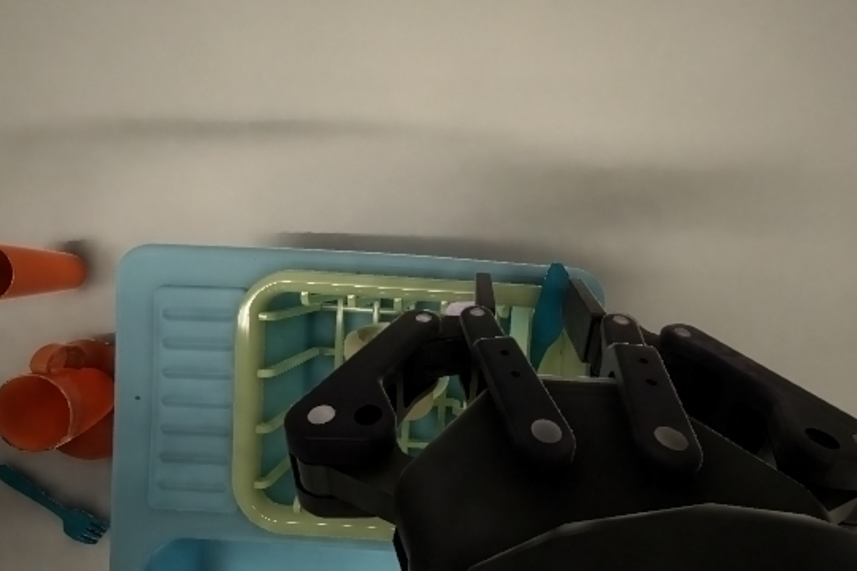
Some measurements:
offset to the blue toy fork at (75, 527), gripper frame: Left: 0.354 meters; down: 0.236 meters; forward: 0.032 meters
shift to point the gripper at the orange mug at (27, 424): Left: 0.359 meters; down: 0.136 meters
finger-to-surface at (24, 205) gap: 0.417 meters
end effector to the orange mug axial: 0.047 meters
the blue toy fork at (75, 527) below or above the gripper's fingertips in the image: Below
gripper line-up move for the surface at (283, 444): Left: 0.145 meters; down: 0.116 meters
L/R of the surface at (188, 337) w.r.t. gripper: Left
